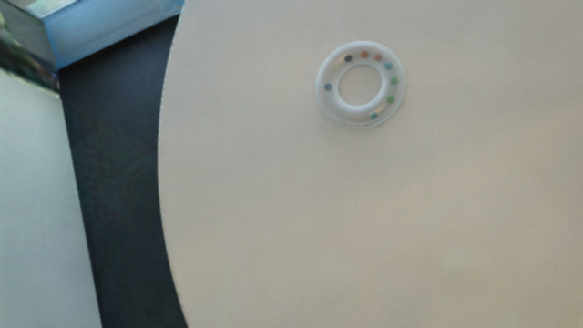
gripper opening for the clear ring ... 0.08 meters
